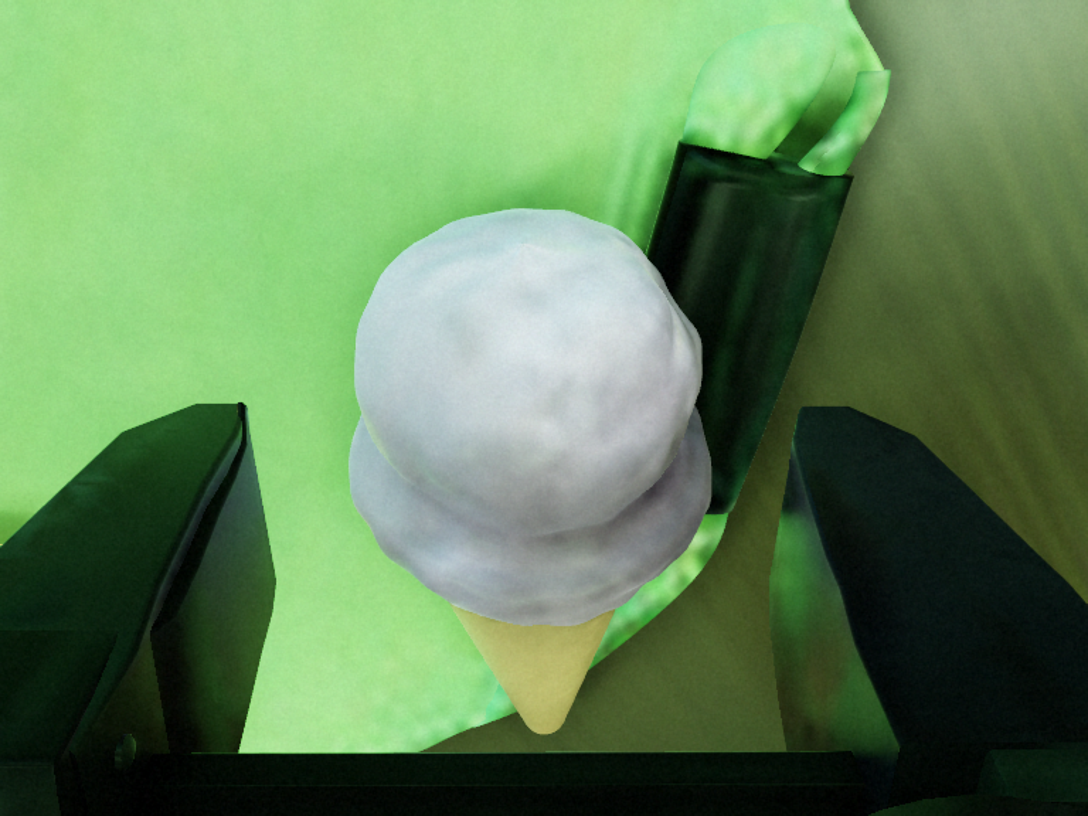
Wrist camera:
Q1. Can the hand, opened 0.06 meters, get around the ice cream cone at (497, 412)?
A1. yes

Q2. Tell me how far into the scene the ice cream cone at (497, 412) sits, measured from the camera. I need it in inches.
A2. 4.0 inches

